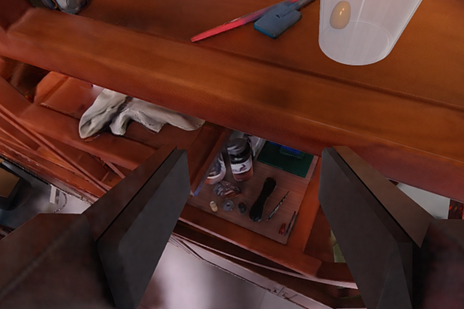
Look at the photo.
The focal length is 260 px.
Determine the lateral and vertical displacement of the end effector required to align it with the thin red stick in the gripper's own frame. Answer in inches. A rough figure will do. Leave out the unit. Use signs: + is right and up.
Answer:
[-1, 2]
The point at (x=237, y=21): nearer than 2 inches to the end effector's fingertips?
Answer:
No.
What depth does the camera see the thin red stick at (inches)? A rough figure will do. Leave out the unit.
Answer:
6
